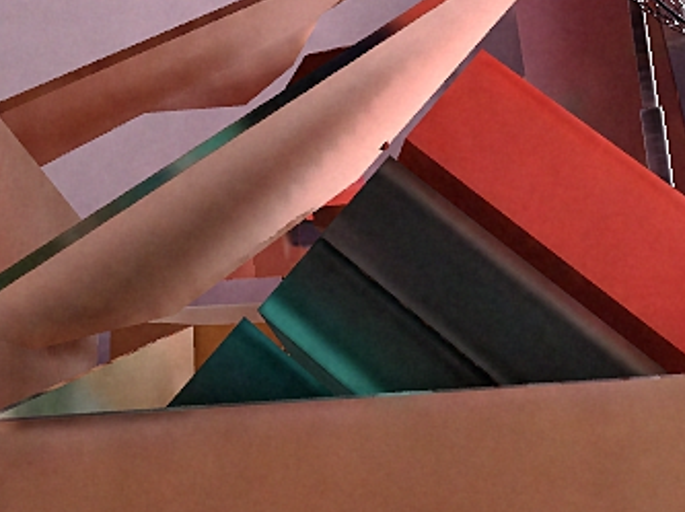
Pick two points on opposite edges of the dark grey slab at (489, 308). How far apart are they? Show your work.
Real size: about 4.6 cm
Edge pixels: (457, 351), (526, 262)
Apparent size = sqrt((526 - 457)^2 + (351 - 262)^2) = 113 px
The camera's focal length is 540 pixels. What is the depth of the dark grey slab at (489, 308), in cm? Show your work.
Distance from the camera = focal length * real size / apparent size = 540 * 4.6 / 113 = 22.0 cm
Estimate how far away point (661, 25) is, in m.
1.371
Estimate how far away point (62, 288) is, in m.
0.219
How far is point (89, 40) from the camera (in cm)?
143.9
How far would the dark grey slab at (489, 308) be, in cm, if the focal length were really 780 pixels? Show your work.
Distance from the camera = focal length * real size / apparent size = 780 * 4.6 / 113 = 31.8 cm
